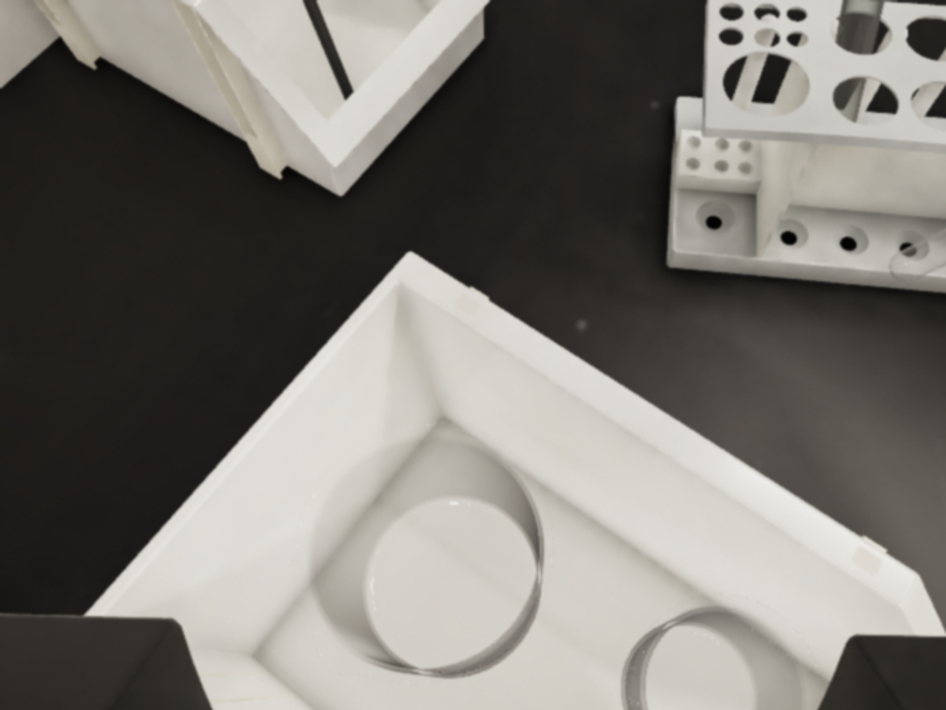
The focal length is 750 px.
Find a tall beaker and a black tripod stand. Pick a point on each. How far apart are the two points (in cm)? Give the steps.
Tall beaker: pixel (438, 514), depth ~ 31.3 cm
Black tripod stand: pixel (325, 42), depth ~ 34.4 cm
Gap in the image plane ~ 21.8 cm
Depth gap = 34.4 - 31.3 = 3.1 cm
Distance = sqrt(gap in the image plane**2 + depth gap**2) = sqrt(21.8**2 + 3.1**2) = 22.0 cm
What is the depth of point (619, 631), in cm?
29.7
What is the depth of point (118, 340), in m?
0.35
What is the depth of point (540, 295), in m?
0.36
